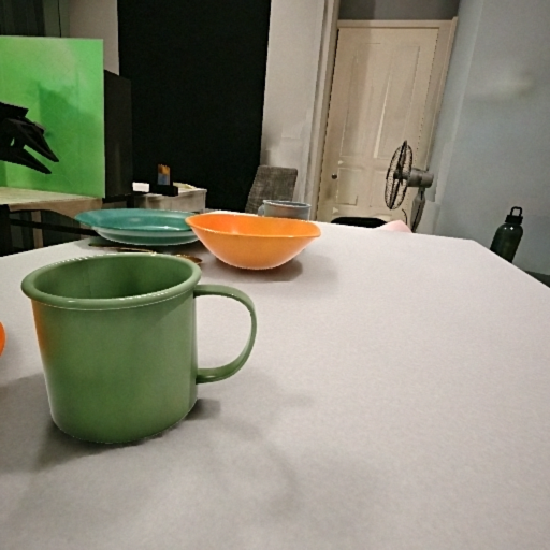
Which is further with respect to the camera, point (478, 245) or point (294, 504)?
point (478, 245)

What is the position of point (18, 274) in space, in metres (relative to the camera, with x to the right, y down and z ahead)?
(-0.294, -0.001, 0.426)

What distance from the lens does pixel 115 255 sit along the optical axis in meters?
0.235

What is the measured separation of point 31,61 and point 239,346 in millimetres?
1454

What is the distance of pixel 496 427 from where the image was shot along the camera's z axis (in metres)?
0.230

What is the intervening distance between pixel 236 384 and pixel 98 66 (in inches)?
52.58

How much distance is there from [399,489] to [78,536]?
0.139 m

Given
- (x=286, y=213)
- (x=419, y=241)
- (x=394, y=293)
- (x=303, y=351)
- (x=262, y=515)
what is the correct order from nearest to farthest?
1. (x=262, y=515)
2. (x=303, y=351)
3. (x=394, y=293)
4. (x=286, y=213)
5. (x=419, y=241)

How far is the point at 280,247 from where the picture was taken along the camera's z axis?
18.94 inches

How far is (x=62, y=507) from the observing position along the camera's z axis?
0.503 ft

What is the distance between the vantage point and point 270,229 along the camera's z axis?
632 mm

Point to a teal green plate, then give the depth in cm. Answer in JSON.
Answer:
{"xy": [132, 223], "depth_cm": 73.8}

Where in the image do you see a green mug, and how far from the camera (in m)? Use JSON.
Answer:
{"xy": [128, 345], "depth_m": 0.173}

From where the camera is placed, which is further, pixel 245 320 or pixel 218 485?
pixel 245 320

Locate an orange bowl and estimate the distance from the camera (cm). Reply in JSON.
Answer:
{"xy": [244, 237], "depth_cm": 46.5}

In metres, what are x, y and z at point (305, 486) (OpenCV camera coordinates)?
(0.014, 0.099, 0.174)

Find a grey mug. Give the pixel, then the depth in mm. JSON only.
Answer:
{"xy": [293, 207], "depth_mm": 638}

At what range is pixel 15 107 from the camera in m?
0.624

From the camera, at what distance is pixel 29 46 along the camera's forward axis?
4.064ft

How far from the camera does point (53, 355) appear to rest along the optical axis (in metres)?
0.175

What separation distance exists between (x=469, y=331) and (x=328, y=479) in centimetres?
26.6
